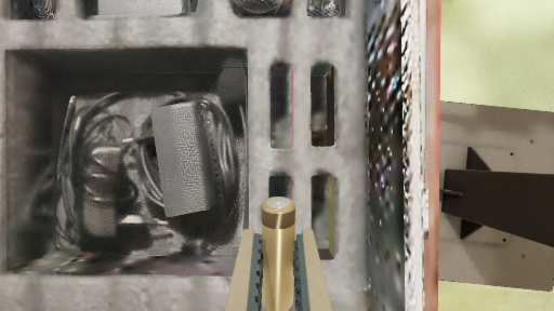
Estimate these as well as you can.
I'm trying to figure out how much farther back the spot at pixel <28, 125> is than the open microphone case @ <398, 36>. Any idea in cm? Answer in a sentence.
From the camera, the spot at pixel <28, 125> is more distant than the open microphone case @ <398, 36> by 5.5cm.
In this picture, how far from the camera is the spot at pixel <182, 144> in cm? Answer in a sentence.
The picture puts the spot at pixel <182, 144> at a depth of 16.0cm.
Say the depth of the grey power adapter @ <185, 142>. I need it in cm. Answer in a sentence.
The range from the camera to the grey power adapter @ <185, 142> is 16.0cm.
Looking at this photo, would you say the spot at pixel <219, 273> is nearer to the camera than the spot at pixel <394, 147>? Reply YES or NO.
NO.
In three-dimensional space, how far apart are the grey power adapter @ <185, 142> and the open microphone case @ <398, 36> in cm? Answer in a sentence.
From the grey power adapter @ <185, 142> to the open microphone case @ <398, 36> it is 13.3cm.
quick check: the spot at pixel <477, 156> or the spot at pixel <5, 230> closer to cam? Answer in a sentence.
Between the spot at pixel <477, 156> and the spot at pixel <5, 230>, the one more in the foreground is the spot at pixel <5, 230>.
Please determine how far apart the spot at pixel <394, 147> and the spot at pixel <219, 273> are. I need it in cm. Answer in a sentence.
The real-world distance between the spot at pixel <394, 147> and the spot at pixel <219, 273> is approximately 13.2cm.
